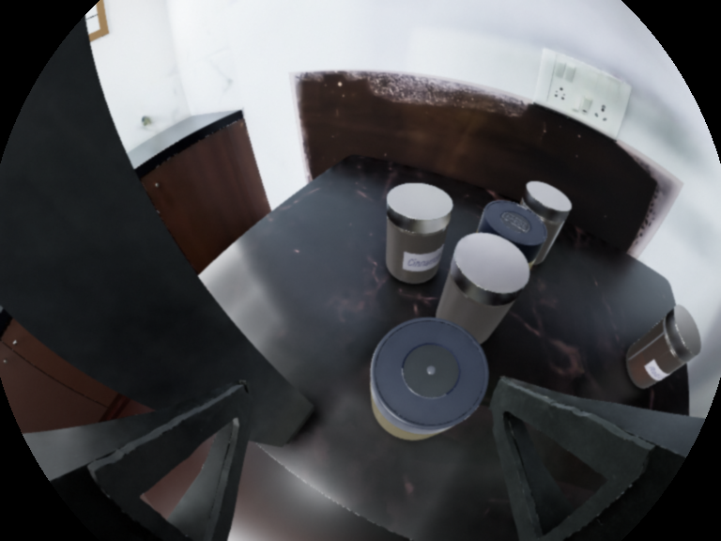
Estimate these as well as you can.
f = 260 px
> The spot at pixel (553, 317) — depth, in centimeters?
That's 29.5 cm.
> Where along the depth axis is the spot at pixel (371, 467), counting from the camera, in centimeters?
Somewhere near 20.4 cm.
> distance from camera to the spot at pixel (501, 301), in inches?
8.1 in, roughly.
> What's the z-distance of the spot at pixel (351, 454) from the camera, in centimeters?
Looks like 21.5 cm.
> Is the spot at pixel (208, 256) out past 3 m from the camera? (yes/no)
No
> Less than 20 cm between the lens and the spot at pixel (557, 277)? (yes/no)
No
